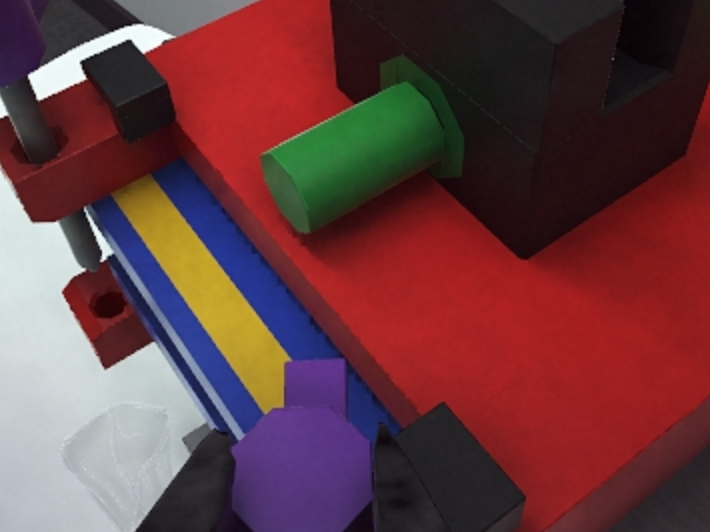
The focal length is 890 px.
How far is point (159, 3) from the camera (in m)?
1.44
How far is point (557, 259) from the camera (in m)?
0.16
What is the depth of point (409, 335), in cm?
15.2
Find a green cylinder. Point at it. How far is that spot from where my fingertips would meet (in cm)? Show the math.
Where the fingertips would meet: at (309, 446), depth ≈ 11.1 cm
Green cylinder: at (389, 155), depth ≈ 15.8 cm
Forward = object depth − fingertip depth = 15.8 − 11.1 = 4.7 cm
Right of the fingertips ≈ 1.2 cm
Down from the fingertips ≈ -3.6 cm
Total distance = √(forward² + right² + down²) = √(4.7² + 1.2² + (-3.6)²) = 6.0 cm
